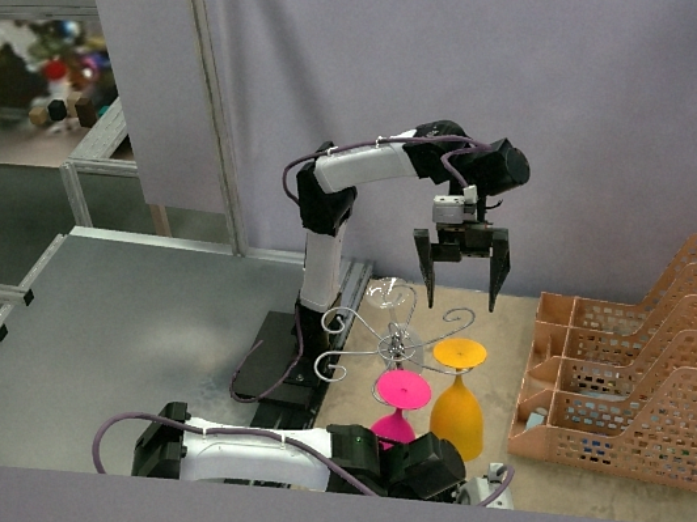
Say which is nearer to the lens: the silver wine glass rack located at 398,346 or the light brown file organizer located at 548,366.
silver wine glass rack
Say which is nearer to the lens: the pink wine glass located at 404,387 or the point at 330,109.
pink wine glass located at 404,387
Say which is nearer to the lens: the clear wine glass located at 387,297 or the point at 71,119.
clear wine glass located at 387,297
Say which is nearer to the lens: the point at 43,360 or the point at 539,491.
point at 539,491
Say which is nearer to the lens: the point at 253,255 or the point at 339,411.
point at 339,411
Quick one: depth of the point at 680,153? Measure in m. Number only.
1.76
